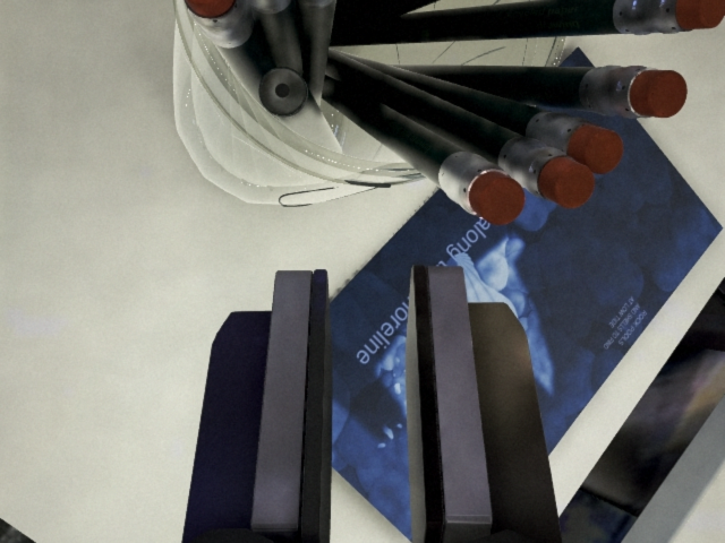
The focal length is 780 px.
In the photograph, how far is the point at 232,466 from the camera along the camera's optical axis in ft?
0.270

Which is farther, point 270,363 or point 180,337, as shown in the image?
point 180,337

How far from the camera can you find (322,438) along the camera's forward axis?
0.269 ft

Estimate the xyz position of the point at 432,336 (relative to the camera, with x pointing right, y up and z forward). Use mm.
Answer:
(8, -8, 92)

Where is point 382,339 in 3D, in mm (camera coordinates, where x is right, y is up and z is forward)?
(7, -26, 294)

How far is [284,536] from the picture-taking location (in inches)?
2.99

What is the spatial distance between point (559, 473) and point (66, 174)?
0.722 feet

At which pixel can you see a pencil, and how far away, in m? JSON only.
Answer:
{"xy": [284, 86], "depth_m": 0.118}

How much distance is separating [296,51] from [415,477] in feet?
0.275

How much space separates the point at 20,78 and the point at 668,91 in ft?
0.723

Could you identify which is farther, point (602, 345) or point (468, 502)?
point (602, 345)

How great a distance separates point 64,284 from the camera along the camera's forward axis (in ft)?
0.869

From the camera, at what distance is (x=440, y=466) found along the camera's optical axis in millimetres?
79

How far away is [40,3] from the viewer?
0.865ft

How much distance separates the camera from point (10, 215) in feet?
0.854

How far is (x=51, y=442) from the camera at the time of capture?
0.864ft

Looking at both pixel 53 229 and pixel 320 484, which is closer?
pixel 320 484

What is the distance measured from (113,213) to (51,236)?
22 mm
